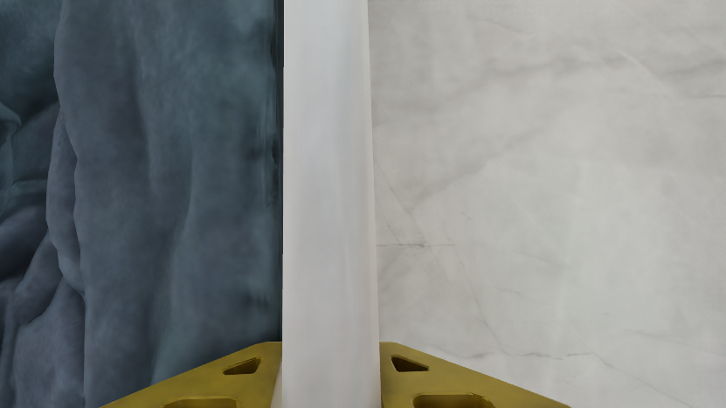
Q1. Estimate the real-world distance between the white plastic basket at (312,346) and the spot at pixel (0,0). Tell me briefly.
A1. The distance is about 216 mm.

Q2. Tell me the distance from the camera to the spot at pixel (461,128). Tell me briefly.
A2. Depth: 221 mm.

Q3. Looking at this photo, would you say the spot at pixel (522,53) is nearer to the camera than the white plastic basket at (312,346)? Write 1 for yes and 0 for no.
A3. 0

